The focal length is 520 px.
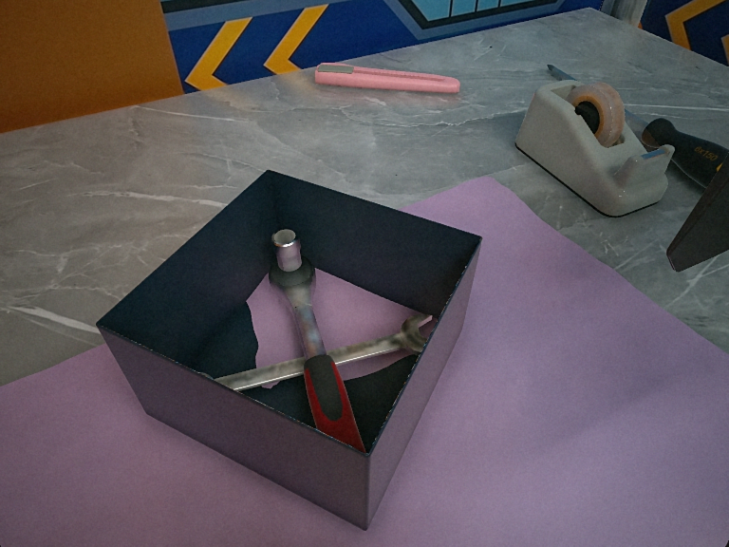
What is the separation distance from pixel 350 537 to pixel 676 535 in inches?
5.55

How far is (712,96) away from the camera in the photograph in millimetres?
515

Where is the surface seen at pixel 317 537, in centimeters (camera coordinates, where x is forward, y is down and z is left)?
(22.4, 11.4, 2.0)

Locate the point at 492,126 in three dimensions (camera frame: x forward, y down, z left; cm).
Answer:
(47.0, -13.2, -11.5)

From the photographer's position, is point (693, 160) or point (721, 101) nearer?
point (693, 160)

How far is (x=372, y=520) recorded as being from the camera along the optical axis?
0.753 ft

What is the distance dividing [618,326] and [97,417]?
29.0 cm

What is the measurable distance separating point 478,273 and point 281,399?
0.147 meters

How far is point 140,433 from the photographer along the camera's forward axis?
257 mm

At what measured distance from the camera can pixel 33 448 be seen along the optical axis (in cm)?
25.1

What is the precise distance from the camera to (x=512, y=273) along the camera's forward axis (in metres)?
0.333

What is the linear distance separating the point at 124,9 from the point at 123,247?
245 millimetres

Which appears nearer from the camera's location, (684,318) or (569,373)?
(569,373)

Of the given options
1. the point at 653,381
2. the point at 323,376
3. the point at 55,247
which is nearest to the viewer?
the point at 323,376

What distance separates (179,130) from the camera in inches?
18.16

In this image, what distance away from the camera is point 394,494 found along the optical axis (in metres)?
0.238

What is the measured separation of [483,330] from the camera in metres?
0.301

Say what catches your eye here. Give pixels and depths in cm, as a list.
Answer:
- white tape dispenser (607,171): 37.5 cm
- silver open-end wrench (376,347): 28.6 cm
- pink utility knife (411,79): 50.8 cm
- dark blue box (169,352): 26.4 cm
